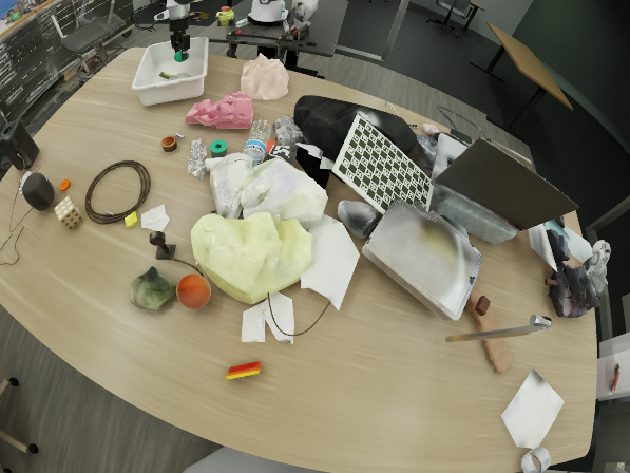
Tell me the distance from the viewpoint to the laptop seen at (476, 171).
It's roughly 58.1 centimeters from the lens.
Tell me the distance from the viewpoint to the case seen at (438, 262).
It's roughly 62.8 centimeters from the lens.
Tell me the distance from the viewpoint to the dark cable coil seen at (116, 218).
It's roughly 61.6 centimeters from the lens.
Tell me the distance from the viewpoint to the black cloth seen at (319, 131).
It's roughly 73.0 centimeters from the lens.
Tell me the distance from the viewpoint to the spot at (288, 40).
It's roughly 103.2 centimeters from the lens.
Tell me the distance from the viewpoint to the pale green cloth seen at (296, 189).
It's roughly 62.5 centimeters from the lens.
